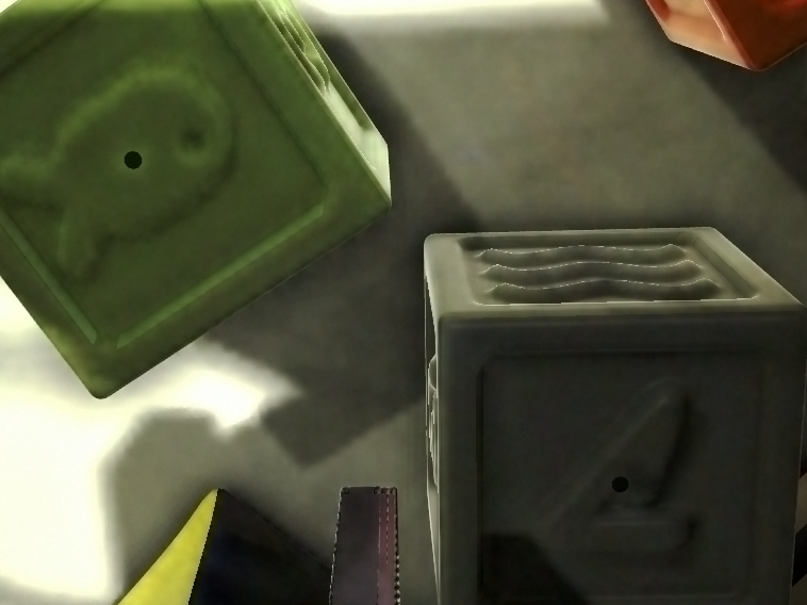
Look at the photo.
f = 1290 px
[request] Which vertical way does the arm shift, in its camera's picture, to aim straight at the green block at pixel (184,149)?
a. up
b. down
[reply] a
[request] Please say distance from gripper finger tip until the surface at (125,487).
a. 1.2 inches
b. 2.4 inches
c. 0.6 inches
d. 4.9 inches
[reply] d
[request] For the surface at (96,325), give the up-or-down offset from the gripper's boresight in the wrist image.
[reply] Up by 0.7 inches
[request] Is the gripper currently to the right of the green block at pixel (184,149), so that it must move left?
a. Yes
b. No
[reply] a
[request] How much reach is still needed along the approach axis to get level with the green block at pixel (184,149)?
a. 0.7 inches
b. 1.1 inches
[reply] b
[request] What's the approach distance from the fingertips to the surface at (96,325)?
a. 6.7 inches
b. 1.1 inches
c. 2.1 inches
d. 3.7 inches
[reply] b
[request] Where is the surface at (96,325) left-right relative to the gripper fingers, and how far?
a. right by 3.1 inches
b. left by 3.1 inches
[reply] b
